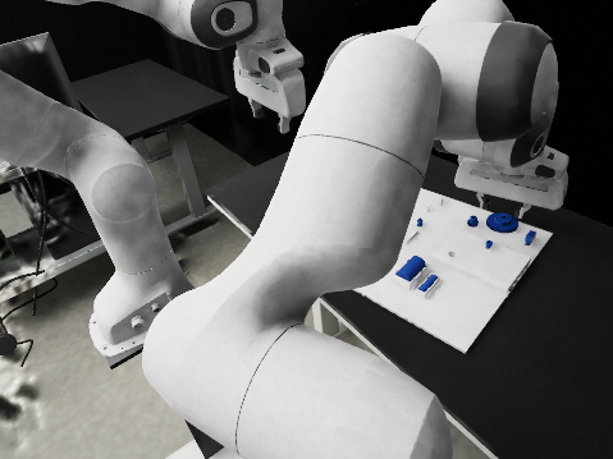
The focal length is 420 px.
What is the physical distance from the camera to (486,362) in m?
0.721

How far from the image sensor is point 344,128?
304 millimetres

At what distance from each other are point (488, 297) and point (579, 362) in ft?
0.539

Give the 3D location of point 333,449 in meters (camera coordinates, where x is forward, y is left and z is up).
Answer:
(0.258, -0.014, -0.133)

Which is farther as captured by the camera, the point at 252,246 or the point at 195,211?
the point at 195,211

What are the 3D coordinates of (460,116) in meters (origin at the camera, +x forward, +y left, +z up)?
(0.384, -0.133, 0.100)

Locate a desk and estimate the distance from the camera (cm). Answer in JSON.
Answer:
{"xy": [167, 106], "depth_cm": 211.5}

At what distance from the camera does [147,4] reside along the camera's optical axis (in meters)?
0.652

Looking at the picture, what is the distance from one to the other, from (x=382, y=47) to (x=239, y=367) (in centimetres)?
25.7

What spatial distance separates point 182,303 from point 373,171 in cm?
18.7

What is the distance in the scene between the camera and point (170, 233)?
2.377 meters

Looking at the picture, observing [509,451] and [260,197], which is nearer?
[509,451]

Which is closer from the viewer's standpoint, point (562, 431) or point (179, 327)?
point (179, 327)

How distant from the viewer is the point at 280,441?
272 mm

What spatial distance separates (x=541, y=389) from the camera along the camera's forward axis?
2.235 feet

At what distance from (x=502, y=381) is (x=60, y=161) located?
774mm

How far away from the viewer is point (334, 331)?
5.660 feet

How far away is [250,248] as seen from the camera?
0.325 meters
